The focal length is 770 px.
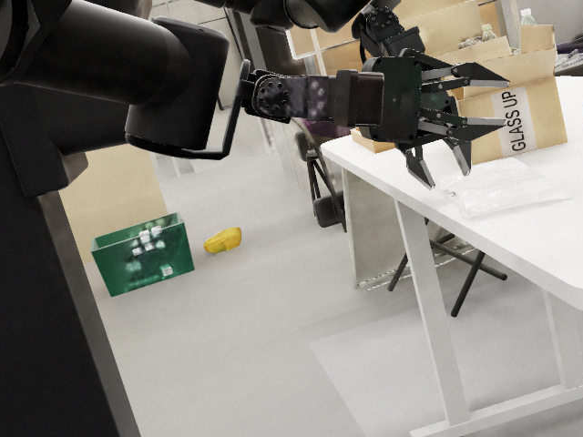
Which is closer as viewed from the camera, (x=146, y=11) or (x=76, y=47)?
(x=76, y=47)

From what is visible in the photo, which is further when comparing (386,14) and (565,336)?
(565,336)

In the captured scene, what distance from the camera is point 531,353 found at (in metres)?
2.228

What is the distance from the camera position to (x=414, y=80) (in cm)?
71.6

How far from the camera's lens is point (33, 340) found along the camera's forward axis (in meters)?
1.034

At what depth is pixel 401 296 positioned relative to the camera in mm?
2921

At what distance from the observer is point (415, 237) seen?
5.593 ft

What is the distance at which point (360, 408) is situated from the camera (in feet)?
7.161

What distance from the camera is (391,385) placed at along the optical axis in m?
2.264

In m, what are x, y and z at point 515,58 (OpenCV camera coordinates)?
(0.308, -0.220, 1.076)

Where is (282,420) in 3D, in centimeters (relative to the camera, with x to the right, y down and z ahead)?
(-2.5, 58.3, 223.4)

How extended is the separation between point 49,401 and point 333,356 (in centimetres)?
159.4

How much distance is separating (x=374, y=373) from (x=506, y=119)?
137.2 cm

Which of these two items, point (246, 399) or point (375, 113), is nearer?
point (375, 113)

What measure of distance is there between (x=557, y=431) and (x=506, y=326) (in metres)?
0.632

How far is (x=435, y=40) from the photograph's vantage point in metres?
2.771

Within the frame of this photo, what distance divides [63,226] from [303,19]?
1.573ft

